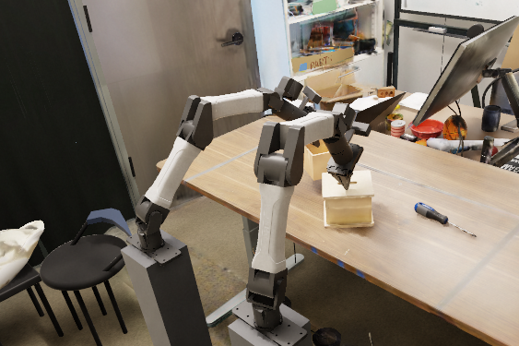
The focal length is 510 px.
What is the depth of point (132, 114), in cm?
299.1
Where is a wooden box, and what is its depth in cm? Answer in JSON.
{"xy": [357, 215], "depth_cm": 151.5}
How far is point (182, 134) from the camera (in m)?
1.445
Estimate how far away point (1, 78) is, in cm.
248.1
